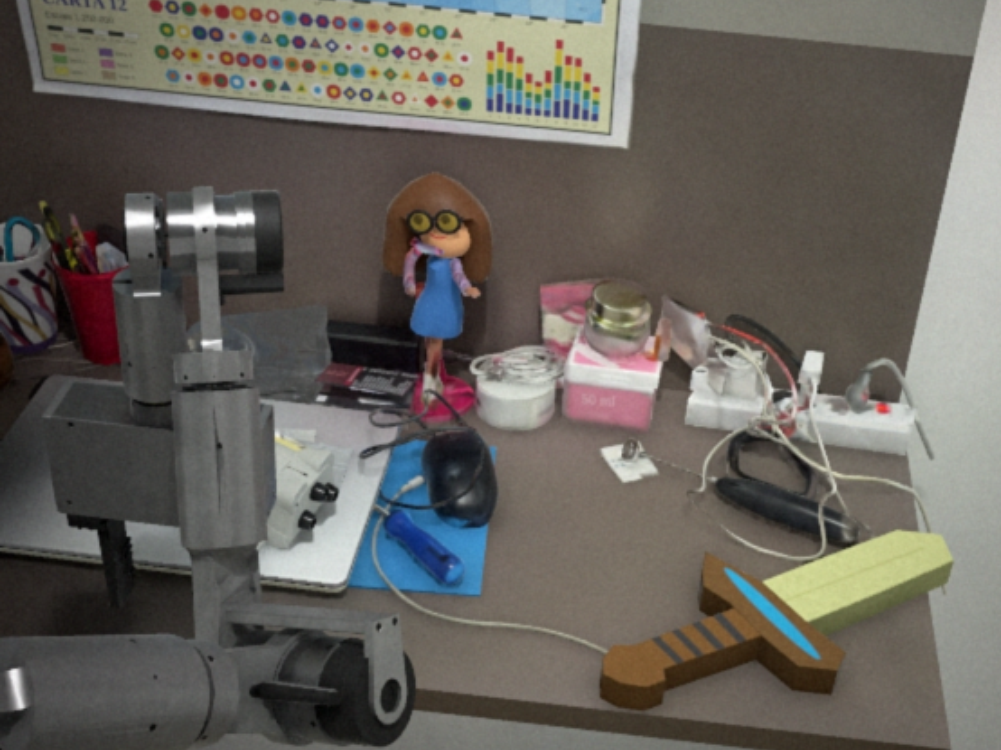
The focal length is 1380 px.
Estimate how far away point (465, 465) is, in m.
1.30
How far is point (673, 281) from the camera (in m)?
1.42
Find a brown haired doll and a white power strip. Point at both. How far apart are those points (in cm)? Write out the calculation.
Brown haired doll: at (459, 239), depth ≈ 131.4 cm
White power strip: at (871, 423), depth ≈ 141.5 cm
Gap across the image ≈ 44.9 cm
Depth gap = 141.5 − 131.4 = 10.1 cm
Distance = √(gap across the image² + depth gap²) = √(44.9² + 10.1²) = 46.0 cm
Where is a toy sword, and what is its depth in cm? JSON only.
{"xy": [857, 586], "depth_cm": 122.3}
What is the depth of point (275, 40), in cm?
130.9
